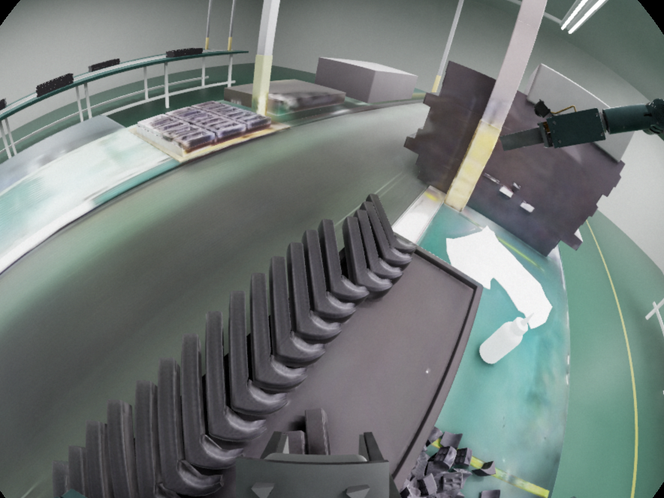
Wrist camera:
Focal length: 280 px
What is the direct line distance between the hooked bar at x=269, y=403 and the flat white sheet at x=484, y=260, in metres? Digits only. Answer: 0.513
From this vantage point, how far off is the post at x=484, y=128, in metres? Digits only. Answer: 0.521
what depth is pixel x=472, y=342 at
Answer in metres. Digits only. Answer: 0.376
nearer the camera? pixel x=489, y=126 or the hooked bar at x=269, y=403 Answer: hooked bar at x=269, y=403
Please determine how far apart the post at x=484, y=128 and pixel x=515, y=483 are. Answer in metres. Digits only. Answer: 0.662
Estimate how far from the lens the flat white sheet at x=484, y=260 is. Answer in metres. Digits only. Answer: 0.518
